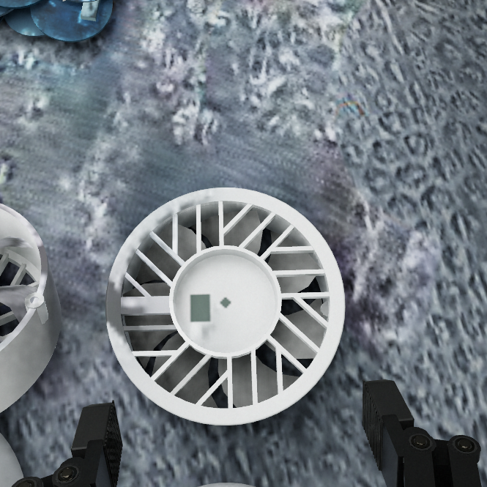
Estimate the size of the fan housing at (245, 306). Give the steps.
Actual span ≈ 7.5 cm
Edges: (105, 306), (344, 306)
Apparent span = 344 - 105 = 239 px
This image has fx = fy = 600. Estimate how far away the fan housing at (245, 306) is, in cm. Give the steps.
Distance = focal length × actual span / apparent span = 600 × 7.5 / 239 = 18.8 cm
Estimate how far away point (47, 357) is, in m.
0.190
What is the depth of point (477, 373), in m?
0.209
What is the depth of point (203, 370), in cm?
20.4
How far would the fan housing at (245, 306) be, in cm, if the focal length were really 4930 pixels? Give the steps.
Distance = focal length × actual span / apparent span = 4930 × 7.5 / 239 = 154.7 cm
